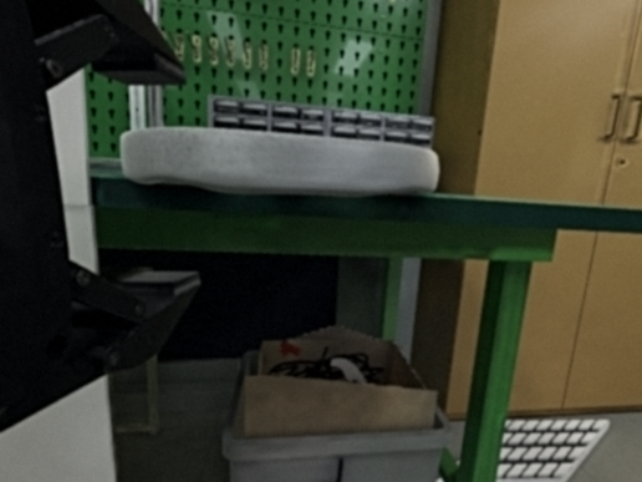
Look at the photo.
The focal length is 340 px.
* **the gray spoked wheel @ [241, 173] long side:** 234 millimeters
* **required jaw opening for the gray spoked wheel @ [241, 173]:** 35 millimeters
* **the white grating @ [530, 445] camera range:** 1143 millimeters
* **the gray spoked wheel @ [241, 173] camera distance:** 206 millimeters
